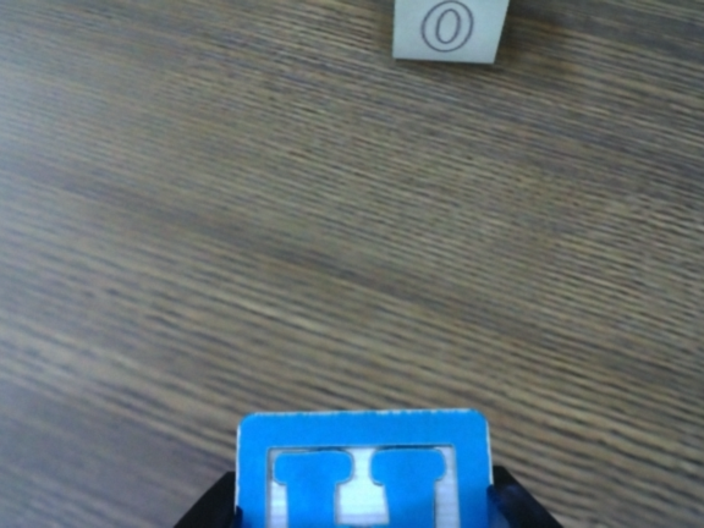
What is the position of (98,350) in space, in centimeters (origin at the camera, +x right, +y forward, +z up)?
(-6.4, 17.5, -2.2)

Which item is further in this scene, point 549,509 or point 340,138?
point 340,138

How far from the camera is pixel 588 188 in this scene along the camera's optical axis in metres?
0.190

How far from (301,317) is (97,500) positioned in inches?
2.53

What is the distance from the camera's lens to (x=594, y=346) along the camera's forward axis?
0.173m

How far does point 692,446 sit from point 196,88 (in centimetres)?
16.3

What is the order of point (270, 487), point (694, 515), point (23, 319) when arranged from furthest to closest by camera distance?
1. point (23, 319)
2. point (694, 515)
3. point (270, 487)

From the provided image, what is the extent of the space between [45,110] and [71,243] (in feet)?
0.152

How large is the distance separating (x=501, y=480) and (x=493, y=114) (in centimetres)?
13.6

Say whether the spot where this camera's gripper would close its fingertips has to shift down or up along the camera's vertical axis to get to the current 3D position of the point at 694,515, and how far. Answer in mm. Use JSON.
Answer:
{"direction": "down", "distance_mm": 24}

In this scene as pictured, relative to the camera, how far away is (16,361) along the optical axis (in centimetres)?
17.4

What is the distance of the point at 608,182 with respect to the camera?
191 millimetres

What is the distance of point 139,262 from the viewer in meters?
0.184

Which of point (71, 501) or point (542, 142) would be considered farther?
point (542, 142)

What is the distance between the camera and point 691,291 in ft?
0.584

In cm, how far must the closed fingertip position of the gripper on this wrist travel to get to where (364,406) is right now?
7.3

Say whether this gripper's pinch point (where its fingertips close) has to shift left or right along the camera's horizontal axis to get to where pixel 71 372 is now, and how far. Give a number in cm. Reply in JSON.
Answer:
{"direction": "left", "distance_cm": 7.2}

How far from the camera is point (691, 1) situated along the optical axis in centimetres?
21.6

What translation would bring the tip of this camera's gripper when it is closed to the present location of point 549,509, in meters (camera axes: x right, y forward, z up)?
(0.043, 0.063, -0.023)

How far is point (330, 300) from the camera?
7.04 inches

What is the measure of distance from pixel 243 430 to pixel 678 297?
0.442ft

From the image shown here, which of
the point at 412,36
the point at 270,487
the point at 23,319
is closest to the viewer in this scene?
the point at 270,487

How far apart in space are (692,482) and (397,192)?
3.93 inches

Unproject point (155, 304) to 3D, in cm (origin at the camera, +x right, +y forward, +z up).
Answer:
(-5.1, 17.9, -1.1)

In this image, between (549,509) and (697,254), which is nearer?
(549,509)

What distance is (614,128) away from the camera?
7.79 inches

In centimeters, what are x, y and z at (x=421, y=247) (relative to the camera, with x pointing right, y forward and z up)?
(1.8, 18.4, 0.4)
